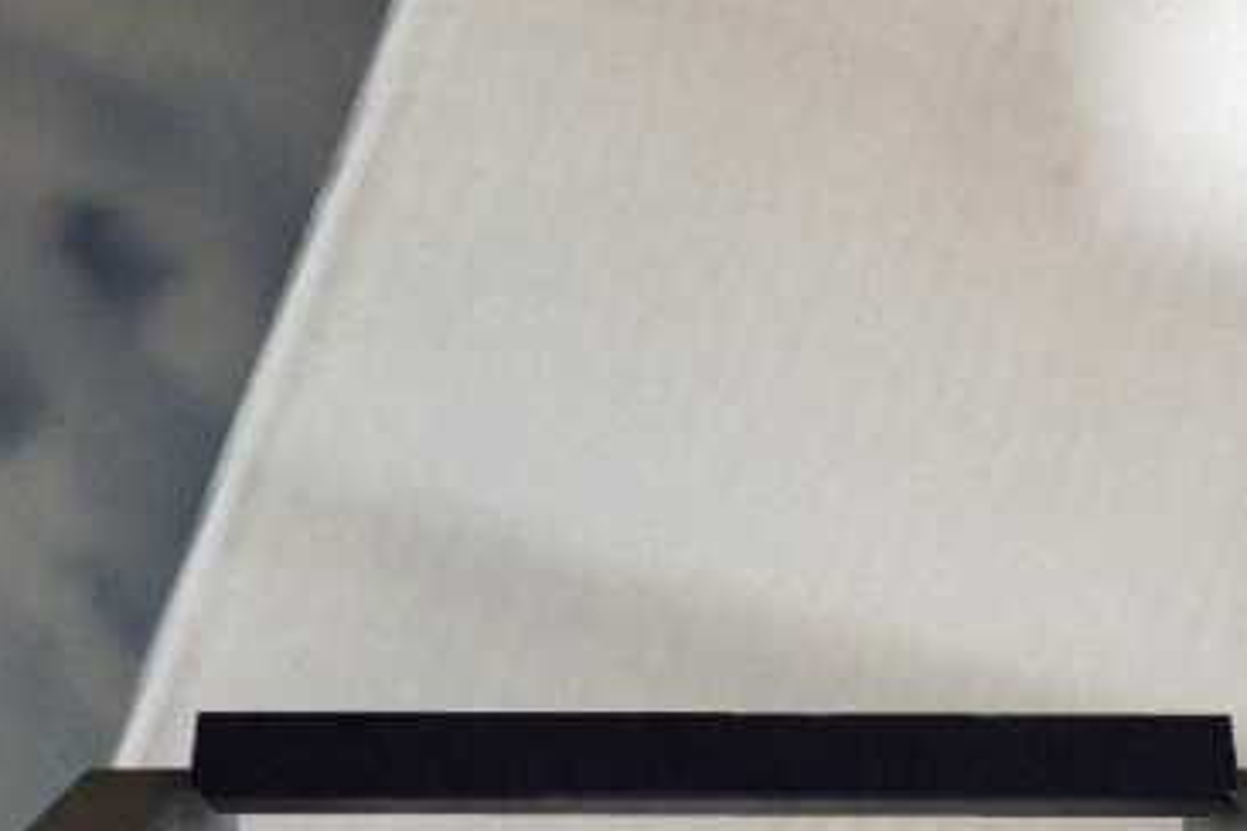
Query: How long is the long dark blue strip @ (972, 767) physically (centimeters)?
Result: close to 5 cm
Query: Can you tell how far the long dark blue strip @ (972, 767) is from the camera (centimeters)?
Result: Maybe 10 cm.
